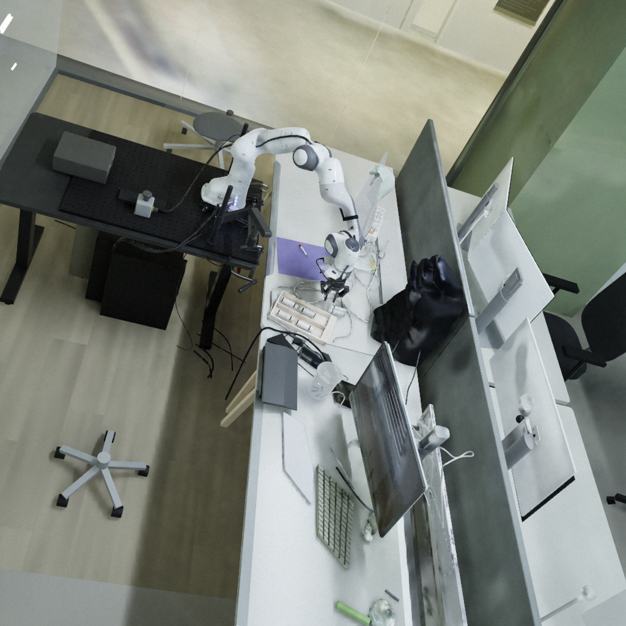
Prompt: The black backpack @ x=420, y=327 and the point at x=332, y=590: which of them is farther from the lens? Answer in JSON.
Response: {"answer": "black backpack @ x=420, y=327"}

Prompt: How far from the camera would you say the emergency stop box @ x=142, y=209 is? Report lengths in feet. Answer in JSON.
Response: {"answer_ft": 10.1}

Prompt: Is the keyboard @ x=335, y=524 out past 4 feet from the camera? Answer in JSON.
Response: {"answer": true}

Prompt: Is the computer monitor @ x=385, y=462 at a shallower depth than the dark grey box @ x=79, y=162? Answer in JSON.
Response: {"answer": true}

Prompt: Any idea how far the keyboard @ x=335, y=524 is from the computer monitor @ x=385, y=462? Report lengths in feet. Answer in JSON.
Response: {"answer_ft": 1.0}

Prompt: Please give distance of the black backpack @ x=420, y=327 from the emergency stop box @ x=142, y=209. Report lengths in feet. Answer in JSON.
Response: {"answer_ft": 4.4}

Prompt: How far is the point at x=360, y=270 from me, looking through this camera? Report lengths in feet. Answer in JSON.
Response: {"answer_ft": 11.4}

